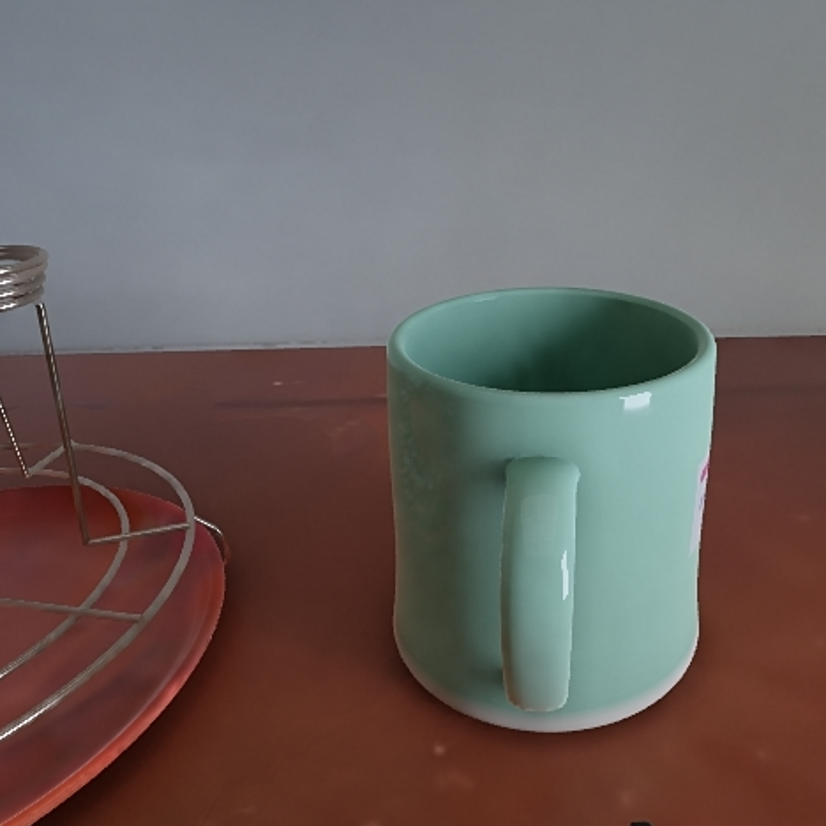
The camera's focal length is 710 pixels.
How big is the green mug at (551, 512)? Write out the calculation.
True size ≈ 13.0 cm
Edges: (551, 287), (551, 732)
Size in the image = 732 - 287 = 445 px
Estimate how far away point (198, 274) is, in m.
0.434
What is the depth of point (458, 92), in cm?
38.7
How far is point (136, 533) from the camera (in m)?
0.219
